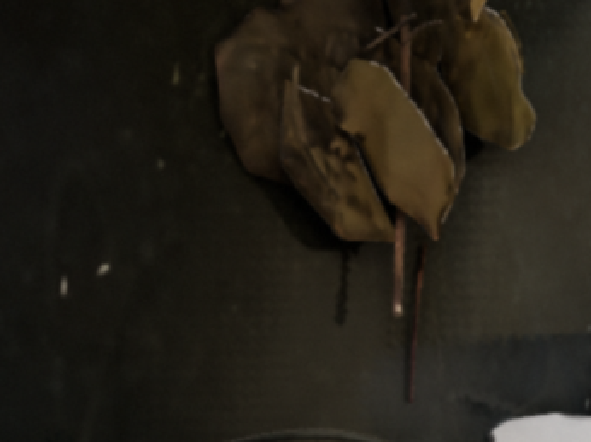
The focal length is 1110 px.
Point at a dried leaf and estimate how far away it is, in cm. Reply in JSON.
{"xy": [390, 135], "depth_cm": 46.6}
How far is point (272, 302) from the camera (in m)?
0.451
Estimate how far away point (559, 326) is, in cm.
56.9
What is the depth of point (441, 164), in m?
0.479
